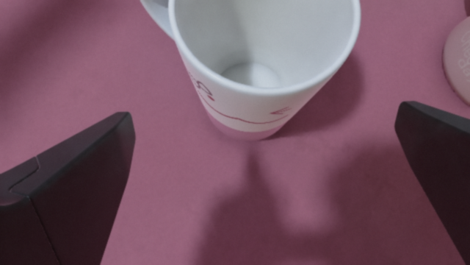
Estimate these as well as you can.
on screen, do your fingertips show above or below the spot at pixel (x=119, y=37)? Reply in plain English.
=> The fingertips appear below the spot at pixel (x=119, y=37) in the frame.
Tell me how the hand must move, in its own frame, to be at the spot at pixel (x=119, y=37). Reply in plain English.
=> The hand-frame displacement from the fingertips to the spot at pixel (x=119, y=37) is 0.091m to the left, 0.017m down and 0.158m forward.
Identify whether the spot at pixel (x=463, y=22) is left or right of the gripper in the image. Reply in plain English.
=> Relative to the end effector, the spot at pixel (x=463, y=22) falls on the right.
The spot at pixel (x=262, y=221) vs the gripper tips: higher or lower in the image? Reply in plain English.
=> The spot at pixel (x=262, y=221) is lower in the image.
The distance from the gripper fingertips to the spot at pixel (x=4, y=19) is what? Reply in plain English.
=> Measured at the fingertips, my distance to the spot at pixel (x=4, y=19) is 0.243m.
